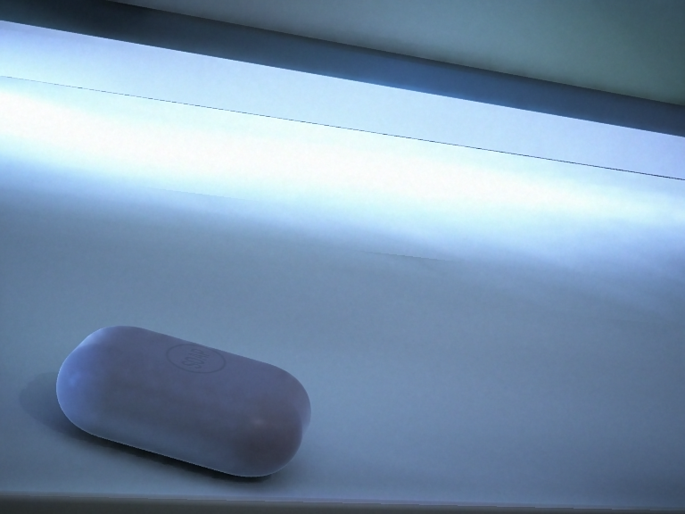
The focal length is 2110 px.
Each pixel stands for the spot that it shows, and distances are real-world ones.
point (398, 45) ↔ point (252, 202) distance: 0.156 m
point (417, 181) depth estimate: 0.981 m
point (417, 181) to point (350, 377) straight line: 0.363 m
Euclidean distance point (40, 158) to point (326, 136): 0.250 m
point (252, 202) depth value: 0.837 m
point (350, 377) distance from lens: 0.626 m
depth to point (40, 158): 0.811 m
point (542, 203) distance from lens: 1.014 m
